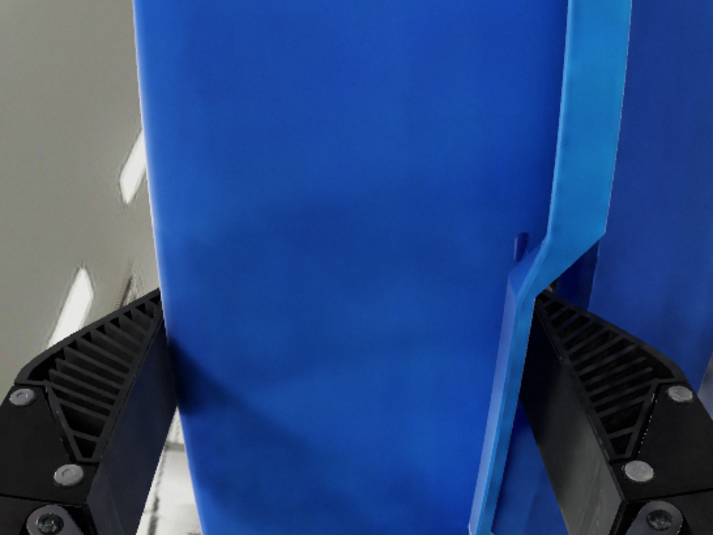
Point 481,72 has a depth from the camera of 11 centimetres.
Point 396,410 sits 14 centimetres from the camera.
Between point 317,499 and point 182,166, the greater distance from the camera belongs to point 317,499.
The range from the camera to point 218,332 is 14 centimetres.
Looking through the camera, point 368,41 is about 11 centimetres away.
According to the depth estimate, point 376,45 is 11 centimetres from the camera.
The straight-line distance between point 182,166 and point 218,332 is 3 centimetres.
